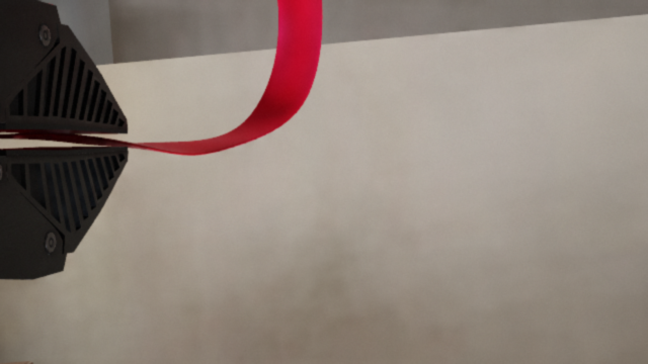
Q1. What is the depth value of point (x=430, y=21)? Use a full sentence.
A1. The distance from the camera to point (x=430, y=21) is 67.6 cm.

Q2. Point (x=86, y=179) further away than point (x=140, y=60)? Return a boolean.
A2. false

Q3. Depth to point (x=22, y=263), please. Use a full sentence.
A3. In camera coordinates, point (x=22, y=263) has a depth of 14.7 cm.

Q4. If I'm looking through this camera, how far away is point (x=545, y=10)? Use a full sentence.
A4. The range from the camera to point (x=545, y=10) is 67.2 cm.

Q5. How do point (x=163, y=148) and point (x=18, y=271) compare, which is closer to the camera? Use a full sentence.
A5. In this photo, of point (x=163, y=148) and point (x=18, y=271), the one closer to the camera is point (x=18, y=271).

